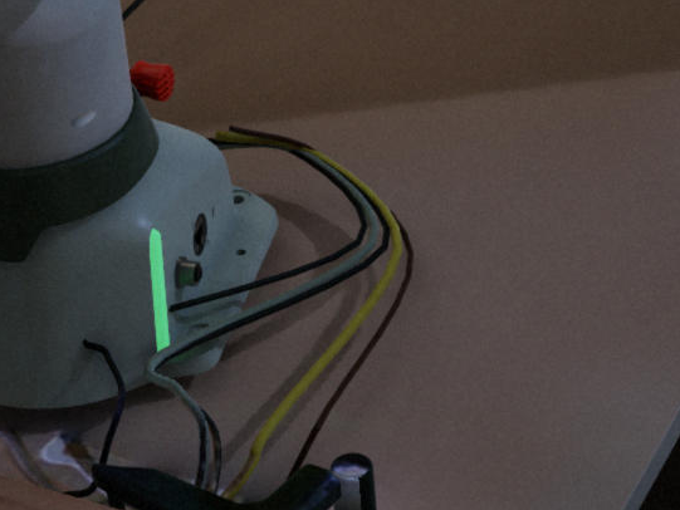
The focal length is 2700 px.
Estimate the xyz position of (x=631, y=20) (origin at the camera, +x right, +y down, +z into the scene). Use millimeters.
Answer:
(187, -150, 1735)

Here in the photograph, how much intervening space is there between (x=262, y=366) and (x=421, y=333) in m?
0.089

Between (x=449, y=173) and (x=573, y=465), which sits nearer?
(x=573, y=465)

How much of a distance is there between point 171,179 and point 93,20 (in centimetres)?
13.2

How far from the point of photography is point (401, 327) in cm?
147.7

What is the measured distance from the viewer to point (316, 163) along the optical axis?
157.3 cm

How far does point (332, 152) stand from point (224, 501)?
1.242 feet

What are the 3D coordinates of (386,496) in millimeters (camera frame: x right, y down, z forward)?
(23, 121, 1358)

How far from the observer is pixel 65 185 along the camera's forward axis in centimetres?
135.5

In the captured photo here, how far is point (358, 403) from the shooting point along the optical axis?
1.423 m

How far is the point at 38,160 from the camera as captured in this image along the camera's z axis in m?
1.348

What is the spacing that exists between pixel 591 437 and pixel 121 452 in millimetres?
243

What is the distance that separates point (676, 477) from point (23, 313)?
4.355ft

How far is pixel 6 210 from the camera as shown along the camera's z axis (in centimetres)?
136.0

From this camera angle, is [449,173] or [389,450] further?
[449,173]

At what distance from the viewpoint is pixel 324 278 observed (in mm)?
1472

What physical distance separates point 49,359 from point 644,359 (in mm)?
314

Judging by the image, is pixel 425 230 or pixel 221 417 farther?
pixel 425 230

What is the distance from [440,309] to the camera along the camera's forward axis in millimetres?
1488

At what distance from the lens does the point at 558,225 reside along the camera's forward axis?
1.548m

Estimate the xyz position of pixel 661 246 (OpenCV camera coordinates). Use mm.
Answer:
(181, -5, 1523)
